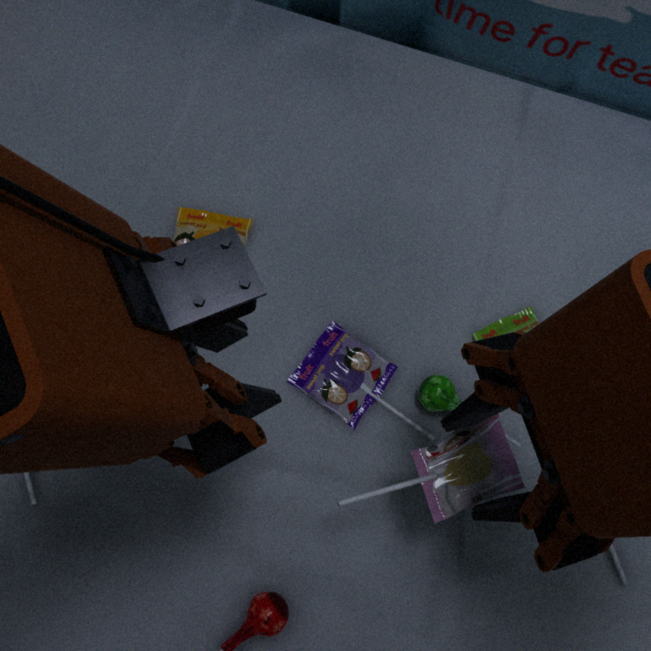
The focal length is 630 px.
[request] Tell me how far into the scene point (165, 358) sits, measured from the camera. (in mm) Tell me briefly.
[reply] About 193 millimetres.
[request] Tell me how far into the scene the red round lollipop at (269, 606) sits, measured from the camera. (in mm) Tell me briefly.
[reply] About 389 millimetres.
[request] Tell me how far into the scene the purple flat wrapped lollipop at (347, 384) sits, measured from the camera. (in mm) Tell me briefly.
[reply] About 455 millimetres.
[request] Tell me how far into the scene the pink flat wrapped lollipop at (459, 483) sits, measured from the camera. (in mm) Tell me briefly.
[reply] About 361 millimetres.
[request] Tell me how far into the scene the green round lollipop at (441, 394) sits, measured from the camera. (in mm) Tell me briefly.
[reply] About 438 millimetres.
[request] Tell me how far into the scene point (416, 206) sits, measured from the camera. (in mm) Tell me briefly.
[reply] About 512 millimetres.
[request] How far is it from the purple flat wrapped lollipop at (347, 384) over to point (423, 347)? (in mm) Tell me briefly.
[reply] My estimate is 66 millimetres.
